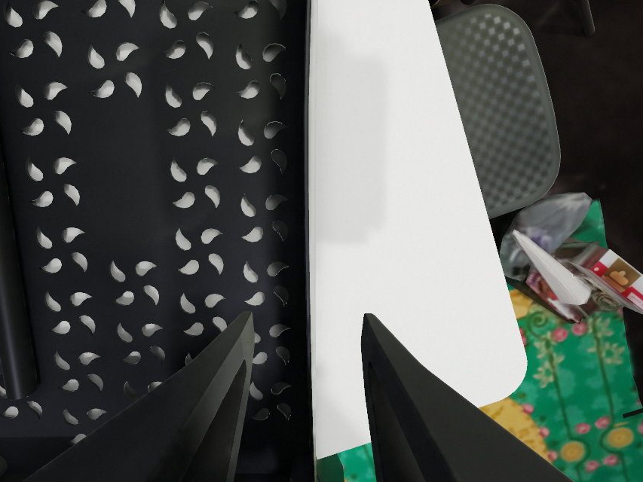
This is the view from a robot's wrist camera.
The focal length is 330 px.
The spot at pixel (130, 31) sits 147 millimetres from the camera.
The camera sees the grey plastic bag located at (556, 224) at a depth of 711 millimetres.
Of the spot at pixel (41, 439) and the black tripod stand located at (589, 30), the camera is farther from the black tripod stand located at (589, 30).
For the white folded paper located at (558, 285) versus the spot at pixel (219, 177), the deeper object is the white folded paper located at (558, 285).
